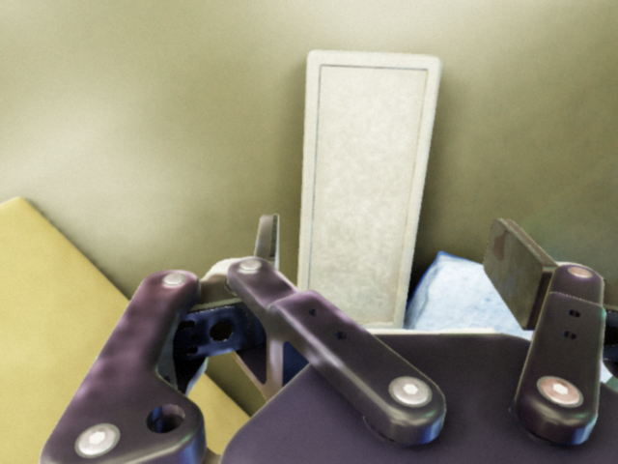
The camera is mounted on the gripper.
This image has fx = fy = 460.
How far off is the spot at column 446, row 193 from the spot at column 263, row 378? I need it in centimeters. Digits only.
Answer:
14.8
Measure the spot at column 524, row 272 to the spot at column 465, row 405, straight line. I need it in centimeters. Digits only.
Answer:
7.0
which is nearer, the spot at column 76, row 189 or the spot at column 263, row 378
Answer:
spot at column 263, row 378
